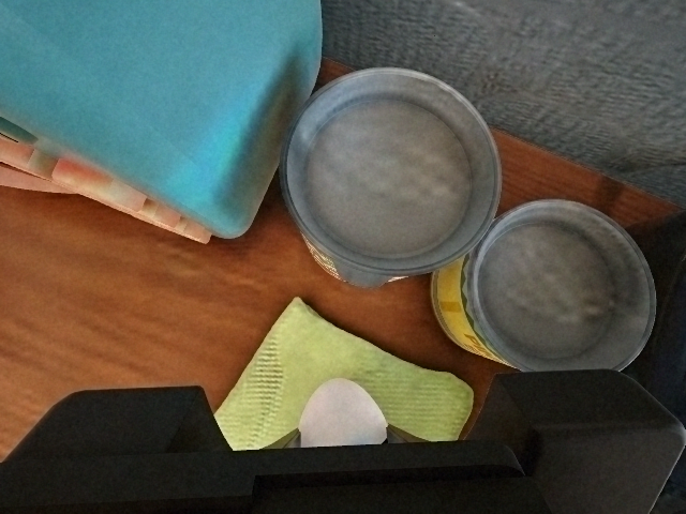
**Question:** Tell me the distance between the tomato sauce can at (388, 160) and the surface at (405, 36). (in centimeters) Digits only.
**Answer:** 9.4

**Question:** Please determine whether the tomato sauce can at (388, 160) is closer to the camera than the surface at (118, 85). Yes or no?
**Answer:** No.

**Question:** i need the depth for the surface at (297, 125)
(in centimeters) Digits only.
**Answer:** 11.0

